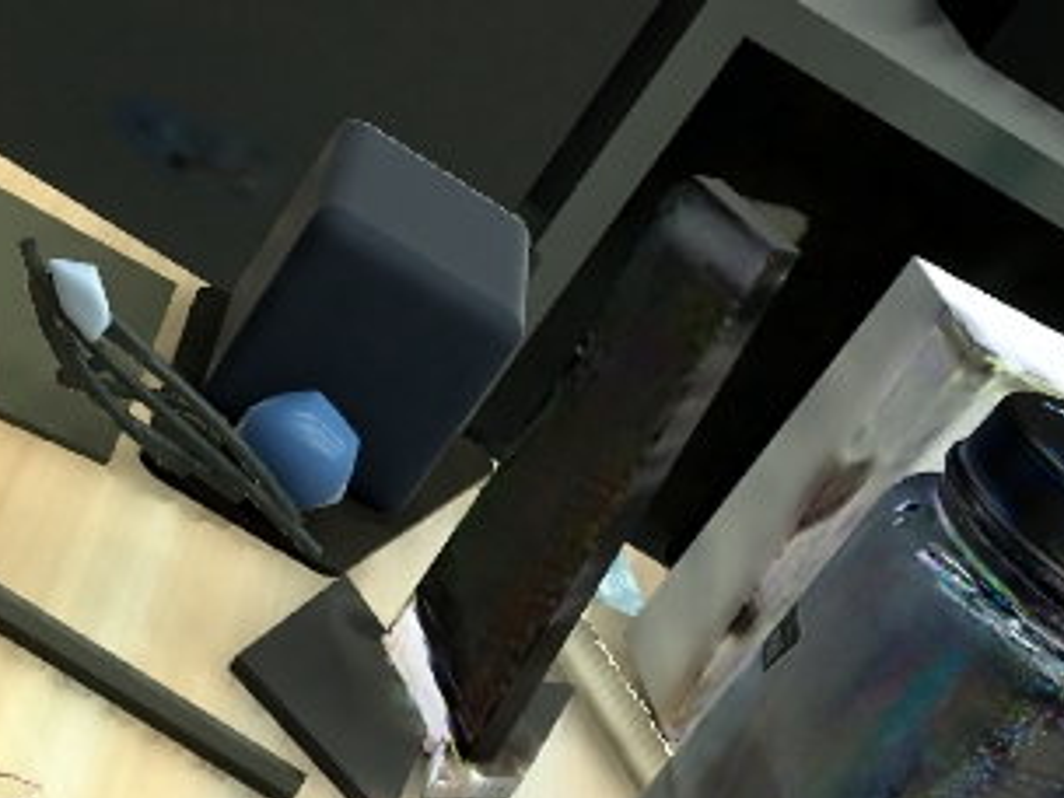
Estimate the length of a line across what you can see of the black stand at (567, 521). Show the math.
Physical size ≈ 16.7 cm
Endpoints: (325, 775), (762, 318)
Size in pixels = √((762 − 325)² + (775 − 318)²) = 632 px
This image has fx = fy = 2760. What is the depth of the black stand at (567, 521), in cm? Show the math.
Distance from the camera = focal length × physical size / size in pixels = 2760 × 16.7 / 632 = 72.9 cm
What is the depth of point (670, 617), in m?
0.900
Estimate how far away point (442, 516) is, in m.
0.920
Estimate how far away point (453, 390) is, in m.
0.850
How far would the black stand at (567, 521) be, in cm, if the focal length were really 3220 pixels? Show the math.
Distance from the camera = focal length × physical size / size in pixels = 3220 × 16.7 / 632 = 85.1 cm
